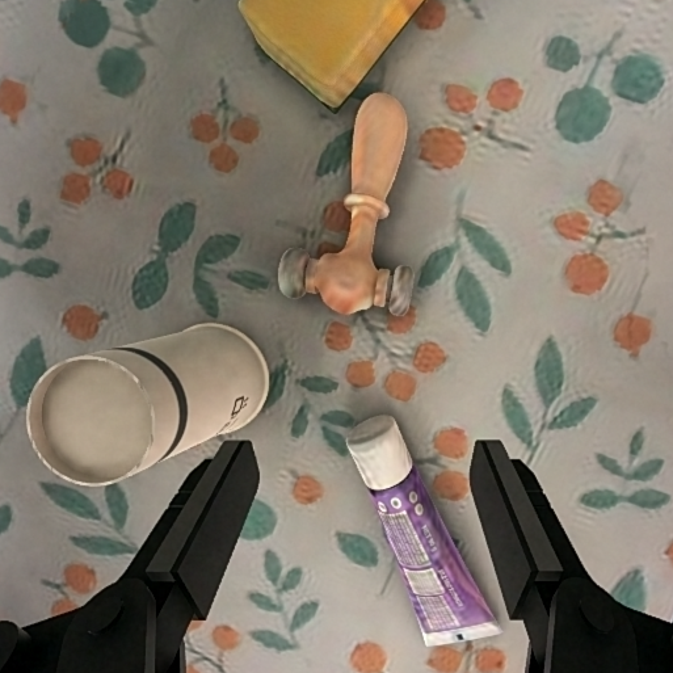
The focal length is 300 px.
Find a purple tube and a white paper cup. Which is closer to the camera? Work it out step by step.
Purple tube: pixel (433, 598), depth ≈ 18.6 cm
White paper cup: pixel (146, 425), depth ≈ 12.3 cm
Comparison: 12.3 < 18.6
Closer: white paper cup
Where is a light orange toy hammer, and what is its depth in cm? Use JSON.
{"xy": [375, 159], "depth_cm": 16.6}
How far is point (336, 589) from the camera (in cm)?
20.9
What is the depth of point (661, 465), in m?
0.198
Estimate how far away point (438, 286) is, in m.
0.197
